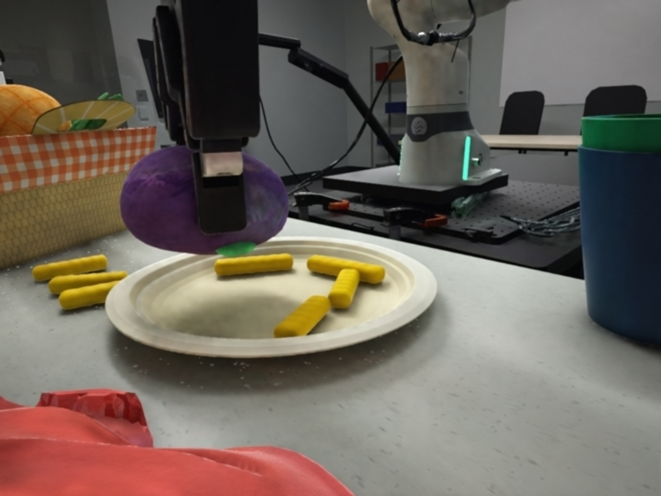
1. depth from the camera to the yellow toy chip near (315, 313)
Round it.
21 centimeters
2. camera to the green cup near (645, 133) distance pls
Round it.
16 centimeters
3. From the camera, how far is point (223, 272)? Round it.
28 centimeters
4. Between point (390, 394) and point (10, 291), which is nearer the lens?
point (390, 394)
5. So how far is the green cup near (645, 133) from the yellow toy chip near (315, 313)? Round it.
15 centimeters
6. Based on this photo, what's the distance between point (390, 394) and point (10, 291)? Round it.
26 centimeters
